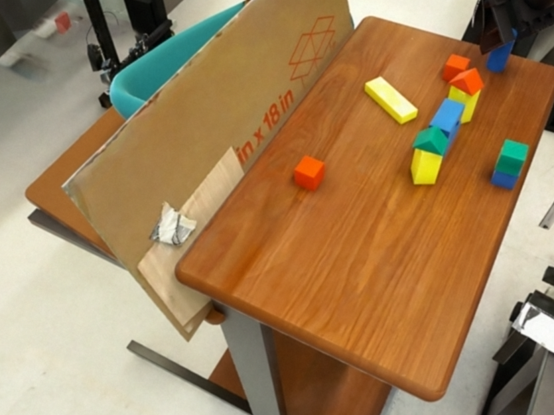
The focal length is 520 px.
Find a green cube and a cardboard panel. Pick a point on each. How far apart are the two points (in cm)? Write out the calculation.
Green cube: pixel (513, 156), depth ≈ 65.2 cm
Cardboard panel: pixel (271, 36), depth ≈ 74.0 cm
Offset across the image ≈ 35.7 cm
Depth offset = 74.0 - 65.2 = 8.8 cm
Distance = √(offset across the image² + depth offset²) = √(35.7² + 8.8²) = 36.8 cm
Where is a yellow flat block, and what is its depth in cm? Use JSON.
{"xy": [383, 88], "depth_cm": 79.4}
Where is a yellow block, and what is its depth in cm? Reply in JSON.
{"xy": [422, 162], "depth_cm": 67.0}
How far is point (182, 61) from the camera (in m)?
0.895
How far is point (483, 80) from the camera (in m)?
0.823
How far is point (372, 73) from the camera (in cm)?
83.6
